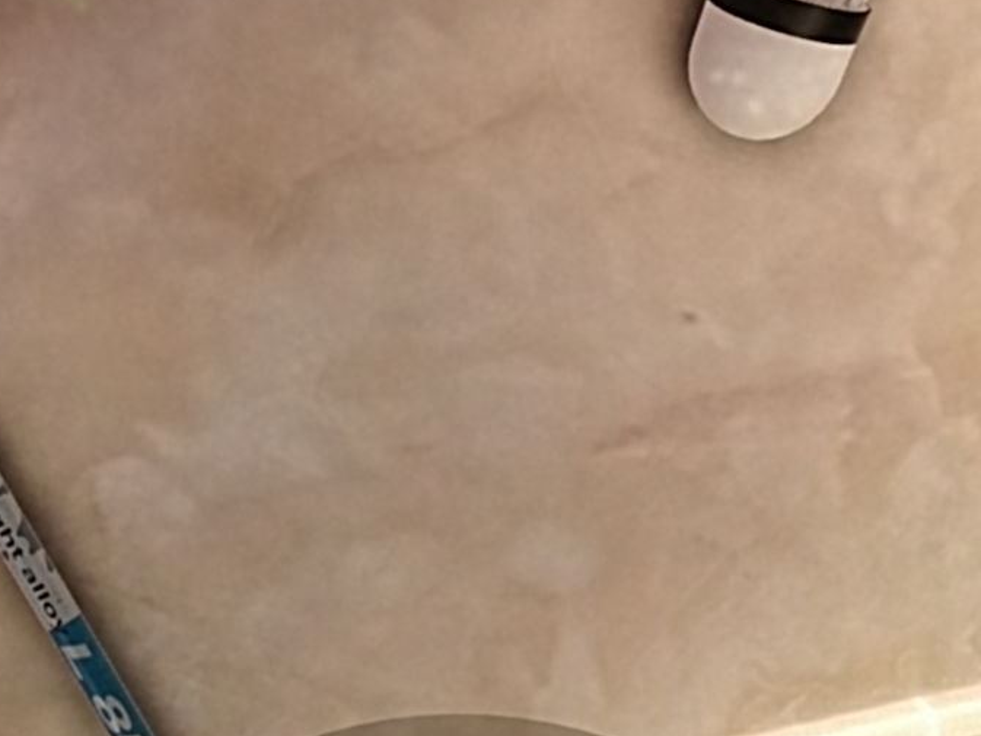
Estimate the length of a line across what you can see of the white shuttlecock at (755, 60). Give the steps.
Physical span ≈ 2.6 cm
Edge pixels: (689, 60), (848, 60)
Span in the image = 848 − 689 = 159 px
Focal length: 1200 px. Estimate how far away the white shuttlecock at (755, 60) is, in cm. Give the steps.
Depth = focal length × physical span ÷ span in the image = 1200 × 2.6 ÷ 159 = 19.6 cm
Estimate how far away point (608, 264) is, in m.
0.227
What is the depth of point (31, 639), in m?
0.238
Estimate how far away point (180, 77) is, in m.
0.213
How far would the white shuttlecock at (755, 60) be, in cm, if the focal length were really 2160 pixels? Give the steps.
Depth = focal length × physical span ÷ span in the image = 2160 × 2.6 ÷ 159 = 35.3 cm
